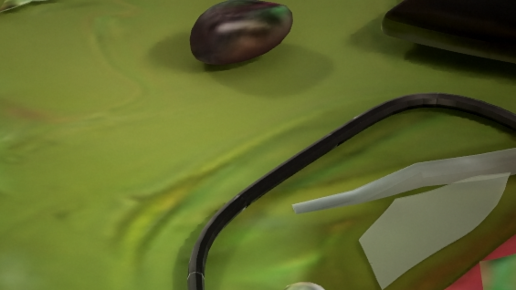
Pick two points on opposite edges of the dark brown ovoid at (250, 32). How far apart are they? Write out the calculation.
Actual size: about 2.9 cm
Endpoints: (190, 32), (289, 32)
Size in the image = 289 - 190 = 99 px
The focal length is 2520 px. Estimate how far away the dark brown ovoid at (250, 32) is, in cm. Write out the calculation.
Distance = focal length * actual size / size in the image = 2520 * 2.9 / 99 = 73.8 cm
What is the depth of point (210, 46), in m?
0.718
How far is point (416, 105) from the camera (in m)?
0.699
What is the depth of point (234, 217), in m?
0.659
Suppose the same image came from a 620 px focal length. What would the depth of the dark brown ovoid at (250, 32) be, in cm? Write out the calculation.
Distance = focal length * actual size / size in the image = 620 * 2.9 / 99 = 18.2 cm
